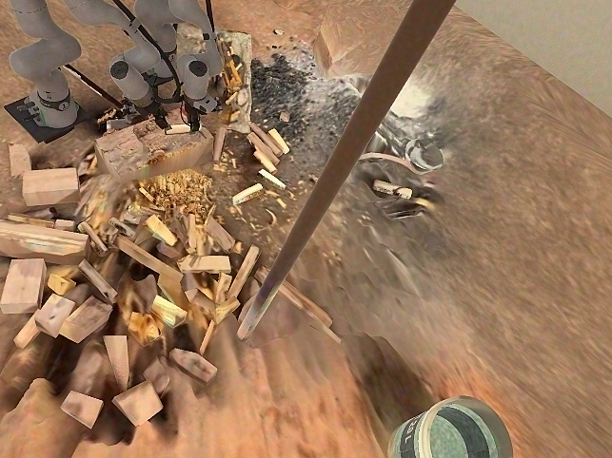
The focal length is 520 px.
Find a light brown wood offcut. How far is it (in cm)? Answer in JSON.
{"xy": [18, 156], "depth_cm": 214.7}
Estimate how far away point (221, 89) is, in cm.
262.9
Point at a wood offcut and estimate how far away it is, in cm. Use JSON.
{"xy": [18, 288], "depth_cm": 176.7}
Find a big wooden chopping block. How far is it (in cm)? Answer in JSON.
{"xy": [148, 159], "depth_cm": 215.0}
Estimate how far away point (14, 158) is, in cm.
213.6
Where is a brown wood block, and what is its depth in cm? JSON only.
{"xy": [53, 181], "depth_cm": 204.3}
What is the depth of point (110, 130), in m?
2.31
